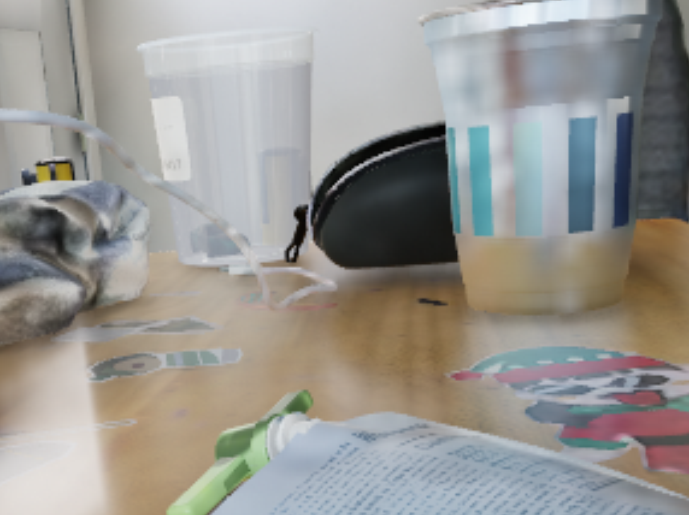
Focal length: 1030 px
Prompt: Please give distance of the striped cup at (555, 126) from the open black case at (362, 210).
A: 0.145 m B: 0.089 m
Response: A: 0.145 m

Prompt: Measured from the camera, is point (319, 217) farther than the striped cup at (555, 126)?
A: No B: Yes
Response: B: Yes

Prompt: the open black case at (362, 210) vs point (591, 172), which is further away
A: point (591, 172) B: the open black case at (362, 210)
Response: B: the open black case at (362, 210)

Prompt: How much distance separates the camera from point (536, 131)?
A: 0.825 m B: 0.213 m C: 0.419 m D: 0.108 m
Response: C: 0.419 m

Prompt: how far away is point (119, 412) from the camera in this shot
A: 0.327 m B: 0.481 m C: 0.222 m D: 0.151 m
Response: A: 0.327 m

Prompt: What's nearer the camera in this picture, point (509, 415) or point (107, 482)?
A: point (509, 415) B: point (107, 482)
Response: B: point (107, 482)

